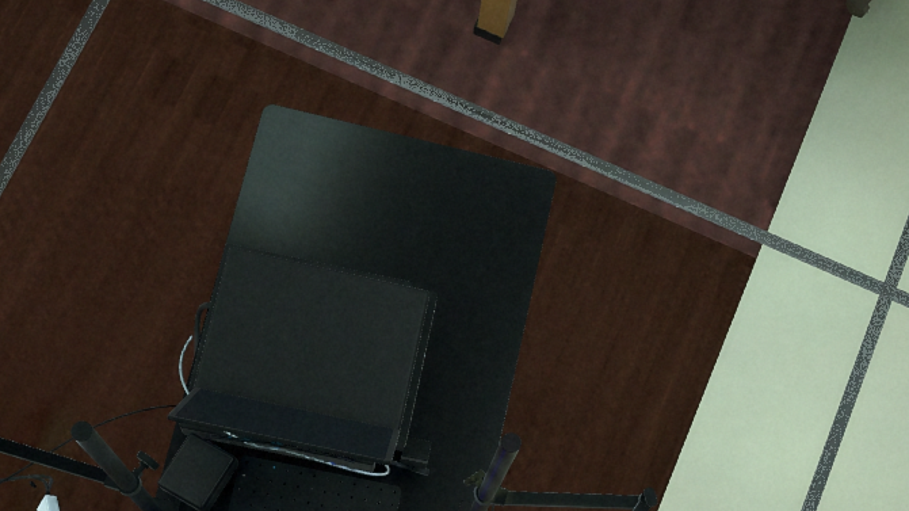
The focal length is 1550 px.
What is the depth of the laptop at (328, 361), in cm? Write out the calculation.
Real span ≈ 37.3 cm
Edges: (207, 335), (411, 380)
Span in pixels = √((411 - 207)² + (380 - 335)²) = 209 px
Depth = focal length · real span / span in pixels = 1550 · 37.3 / 209 = 276.6 cm
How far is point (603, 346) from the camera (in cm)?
390.3
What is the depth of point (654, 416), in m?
3.877
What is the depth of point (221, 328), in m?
2.787
